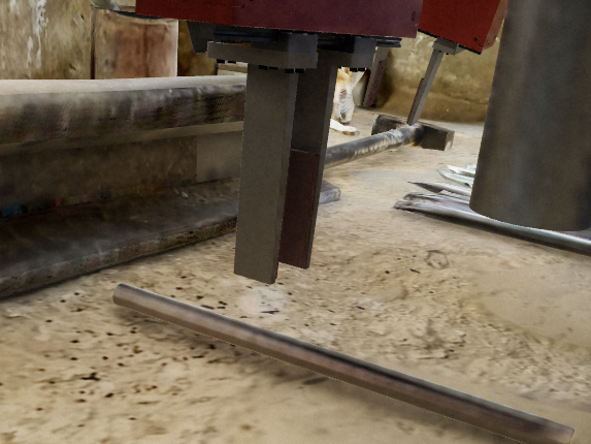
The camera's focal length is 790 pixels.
- I'd like to know the distance between the silver metal rod at x=444, y=403 and point x=374, y=7.
- 6.8 inches
- Say the depth of the silver metal rod at x=444, y=403.
- 12.9 inches
- Give me the depth of point x=487, y=205.
- 5.1 inches
- Find the depth of point x=214, y=78.
- 23.2 inches
- Find the distance between point x=131, y=193 and the camera.
- 21.1 inches
- Compute the depth of point x=374, y=7 in camera coordinates.
- 13.8 inches
- closer one? point x=432, y=394 / point x=64, y=92
- point x=432, y=394
